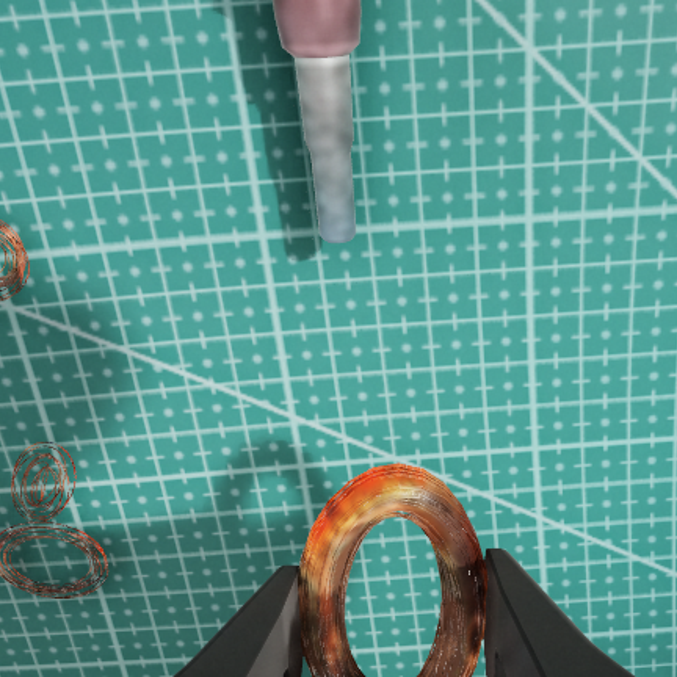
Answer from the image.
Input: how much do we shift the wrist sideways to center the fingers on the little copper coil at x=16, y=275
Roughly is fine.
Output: It comes to 0.07 meters to the left.
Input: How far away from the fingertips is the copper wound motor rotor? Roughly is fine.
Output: About 0.08 meters straight-line.
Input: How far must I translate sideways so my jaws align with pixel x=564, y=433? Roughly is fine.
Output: That's 0.04 meters to the right.
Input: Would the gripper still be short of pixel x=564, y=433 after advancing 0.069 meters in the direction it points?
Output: No.
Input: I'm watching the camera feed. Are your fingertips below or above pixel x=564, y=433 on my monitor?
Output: The fingertips appear below pixel x=564, y=433 in the camera image.
